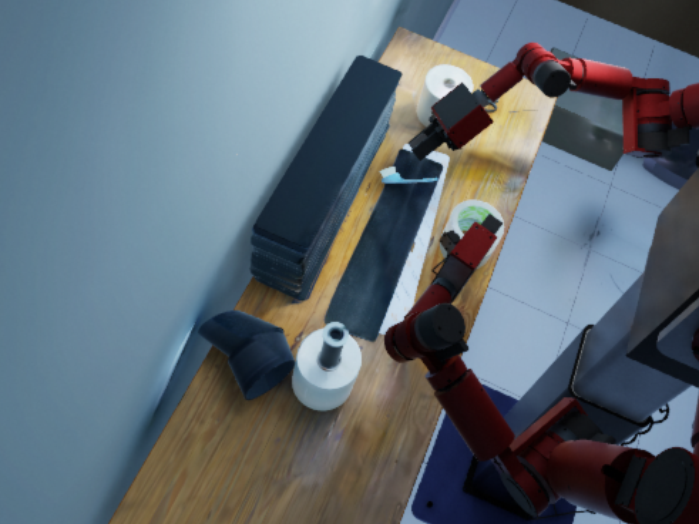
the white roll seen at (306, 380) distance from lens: 1.26 meters.
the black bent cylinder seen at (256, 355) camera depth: 1.27 meters.
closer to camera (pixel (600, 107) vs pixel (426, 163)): Pixel (426, 163).
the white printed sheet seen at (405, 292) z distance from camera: 1.47 meters.
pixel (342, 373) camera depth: 1.27 meters.
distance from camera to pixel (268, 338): 1.29 meters.
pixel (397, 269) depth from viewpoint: 1.49 meters.
